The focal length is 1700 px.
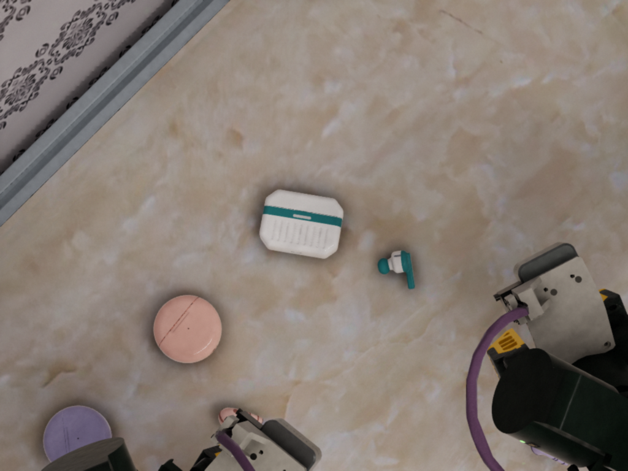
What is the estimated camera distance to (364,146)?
1325 mm

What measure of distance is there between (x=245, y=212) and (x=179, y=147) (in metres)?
0.073

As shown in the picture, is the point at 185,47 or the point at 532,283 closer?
the point at 532,283

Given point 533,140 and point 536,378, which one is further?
point 533,140

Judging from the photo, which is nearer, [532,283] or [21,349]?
[532,283]

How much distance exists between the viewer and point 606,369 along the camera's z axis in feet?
3.687

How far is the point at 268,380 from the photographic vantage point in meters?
1.290

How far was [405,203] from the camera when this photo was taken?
1.316m

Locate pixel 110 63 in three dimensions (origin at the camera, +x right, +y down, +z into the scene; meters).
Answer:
(-0.164, -0.139, 1.373)

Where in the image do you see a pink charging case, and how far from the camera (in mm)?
(186, 316), 1278 mm

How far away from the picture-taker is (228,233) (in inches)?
51.68

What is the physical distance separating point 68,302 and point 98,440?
4.43 inches

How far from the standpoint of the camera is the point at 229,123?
133.0cm

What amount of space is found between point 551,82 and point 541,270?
9.84 inches

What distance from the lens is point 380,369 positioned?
129.1 cm

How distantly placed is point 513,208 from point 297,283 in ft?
0.580

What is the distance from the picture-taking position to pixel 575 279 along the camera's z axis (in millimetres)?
1101

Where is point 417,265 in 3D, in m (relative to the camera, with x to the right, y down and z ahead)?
(0.079, 0.023, 1.306)

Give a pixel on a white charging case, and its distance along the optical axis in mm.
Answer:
[324, 216], 1292 mm
